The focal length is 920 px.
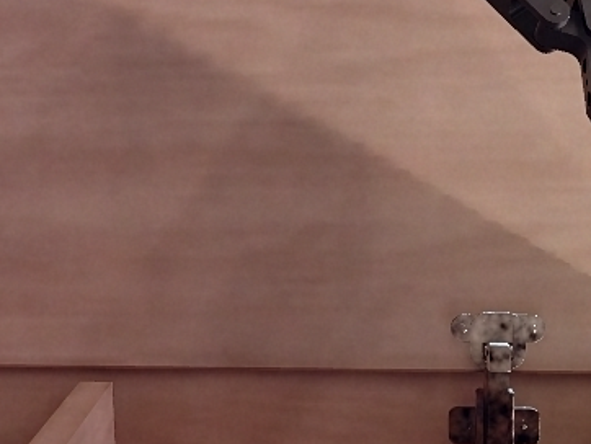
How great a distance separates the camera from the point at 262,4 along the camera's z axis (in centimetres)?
65.0

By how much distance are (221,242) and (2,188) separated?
0.165 meters

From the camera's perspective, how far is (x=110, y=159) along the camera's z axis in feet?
2.164

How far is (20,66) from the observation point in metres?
0.664

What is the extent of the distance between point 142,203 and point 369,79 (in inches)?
7.25

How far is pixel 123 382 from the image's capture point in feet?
2.212

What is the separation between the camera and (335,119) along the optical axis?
0.647 m

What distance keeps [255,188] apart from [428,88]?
0.140 metres

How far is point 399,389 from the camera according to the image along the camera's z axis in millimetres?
659

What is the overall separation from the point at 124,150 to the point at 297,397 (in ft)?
0.711

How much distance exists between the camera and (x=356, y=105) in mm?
646

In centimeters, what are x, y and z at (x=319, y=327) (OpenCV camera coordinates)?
(1.7, 7.4, 64.9)

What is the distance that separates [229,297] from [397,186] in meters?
0.142

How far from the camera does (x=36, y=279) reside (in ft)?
2.180

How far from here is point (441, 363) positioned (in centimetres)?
64.3

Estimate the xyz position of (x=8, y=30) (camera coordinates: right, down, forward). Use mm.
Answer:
(-209, -140, 664)

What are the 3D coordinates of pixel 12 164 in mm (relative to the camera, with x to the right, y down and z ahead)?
(-205, -42, 665)

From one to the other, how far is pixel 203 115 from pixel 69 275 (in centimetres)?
15.0
